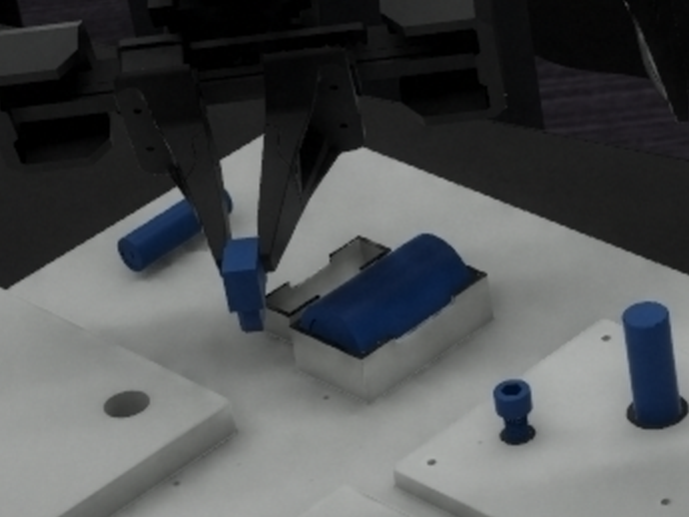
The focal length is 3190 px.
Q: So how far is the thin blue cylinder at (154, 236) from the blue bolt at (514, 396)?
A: Roughly 21.3 cm.
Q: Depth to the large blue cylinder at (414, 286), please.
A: Roughly 116.6 cm.
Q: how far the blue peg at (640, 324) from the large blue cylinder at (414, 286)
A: Roughly 11.2 cm.
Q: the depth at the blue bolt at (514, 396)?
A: Roughly 109.9 cm.
